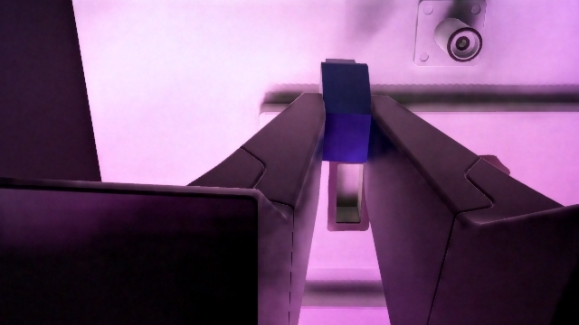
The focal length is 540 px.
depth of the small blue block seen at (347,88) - 0.106 m
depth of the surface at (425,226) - 0.072 m
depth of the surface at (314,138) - 0.083 m
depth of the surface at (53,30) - 0.154 m
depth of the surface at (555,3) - 0.142 m
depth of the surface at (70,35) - 0.155 m
